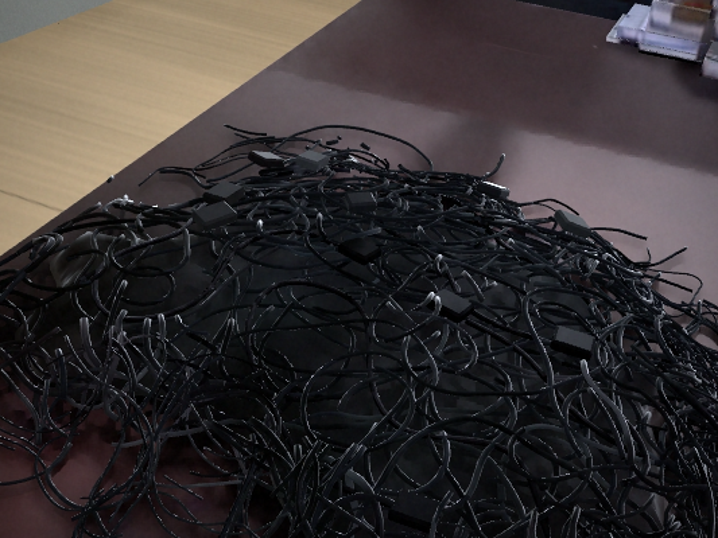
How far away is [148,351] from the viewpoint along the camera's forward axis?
0.699 ft

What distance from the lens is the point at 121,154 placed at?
6.290 feet

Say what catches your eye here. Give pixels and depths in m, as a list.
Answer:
- small black block (450, 301): 0.226 m

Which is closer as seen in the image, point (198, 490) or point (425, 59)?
point (198, 490)

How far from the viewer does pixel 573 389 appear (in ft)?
0.72

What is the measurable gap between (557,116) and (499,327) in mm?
158

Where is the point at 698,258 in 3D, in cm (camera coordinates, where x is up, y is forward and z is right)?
(0.3, 28.8, 9.7)

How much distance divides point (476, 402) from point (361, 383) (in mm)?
30

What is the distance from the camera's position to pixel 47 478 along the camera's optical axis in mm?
199

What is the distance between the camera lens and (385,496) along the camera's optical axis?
18.4cm

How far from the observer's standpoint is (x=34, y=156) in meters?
1.89

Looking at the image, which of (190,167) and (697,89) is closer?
(190,167)

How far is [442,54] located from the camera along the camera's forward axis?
1.322ft

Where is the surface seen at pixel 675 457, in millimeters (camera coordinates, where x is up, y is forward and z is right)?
(-37, 195, 62)

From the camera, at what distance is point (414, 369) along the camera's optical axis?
0.21 meters

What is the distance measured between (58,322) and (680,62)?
28.9 cm

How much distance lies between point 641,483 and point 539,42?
262mm

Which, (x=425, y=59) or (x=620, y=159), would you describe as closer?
(x=620, y=159)
